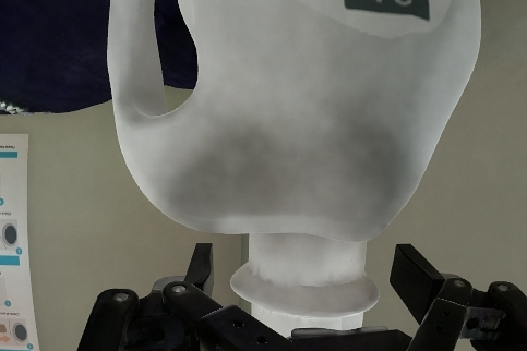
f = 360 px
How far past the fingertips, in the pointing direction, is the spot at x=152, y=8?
Roughly 1.7 inches.
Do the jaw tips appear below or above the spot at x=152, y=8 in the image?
The jaw tips appear below the spot at x=152, y=8 in the image.
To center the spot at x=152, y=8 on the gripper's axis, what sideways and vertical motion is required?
3.1 inches to the left and 4.9 inches up.
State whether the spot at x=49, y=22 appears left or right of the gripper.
Looks like left.
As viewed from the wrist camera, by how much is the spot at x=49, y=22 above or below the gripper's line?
Target offset 5.5 inches up.
